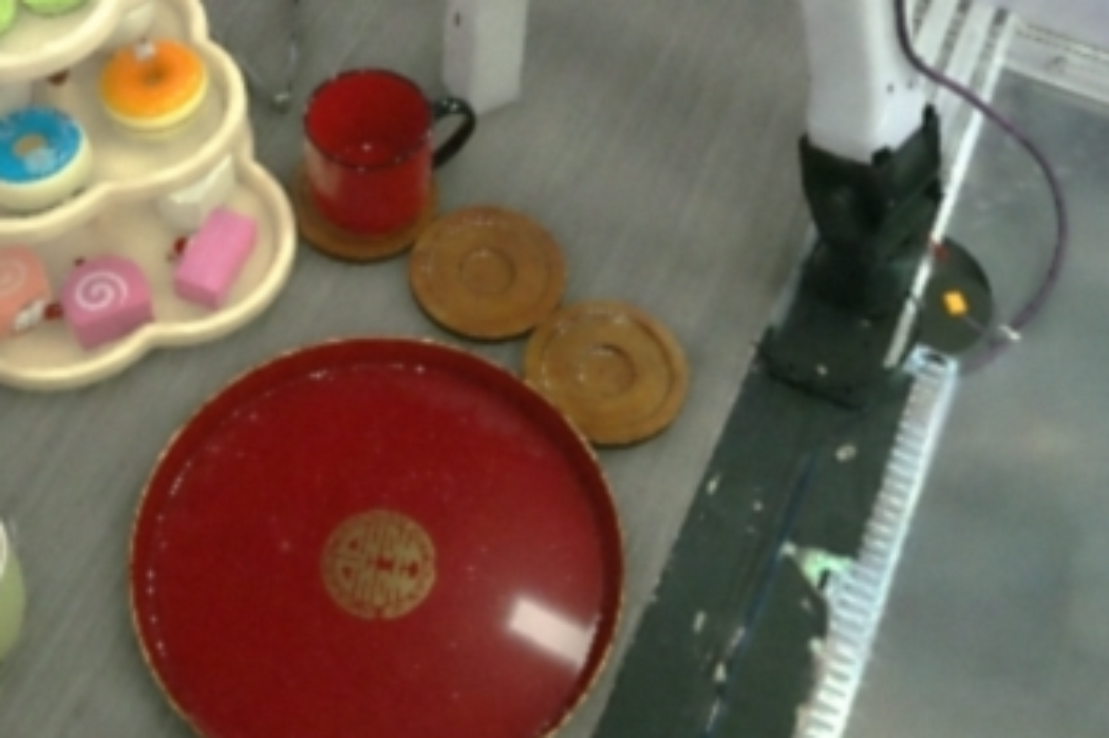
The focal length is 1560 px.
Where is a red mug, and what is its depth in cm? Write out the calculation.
Position in the image: (384, 191)
Edge pixels: (389, 69), (389, 233)
Span in the image = 233 - 69 = 164 px
Physical span ≈ 11.5 cm
Depth = focal length · physical span / span in the image = 1560 · 11.5 / 164 = 109.4 cm
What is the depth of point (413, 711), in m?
0.918
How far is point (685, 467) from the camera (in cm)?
102.1
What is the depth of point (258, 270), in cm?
110.4
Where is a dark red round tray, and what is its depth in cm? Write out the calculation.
Position in the image: (350, 498)
Edge pixels: (126, 570), (626, 570)
Span in the image = 626 - 126 = 500 px
Physical span ≈ 30.6 cm
Depth = focal length · physical span / span in the image = 1560 · 30.6 / 500 = 95.5 cm
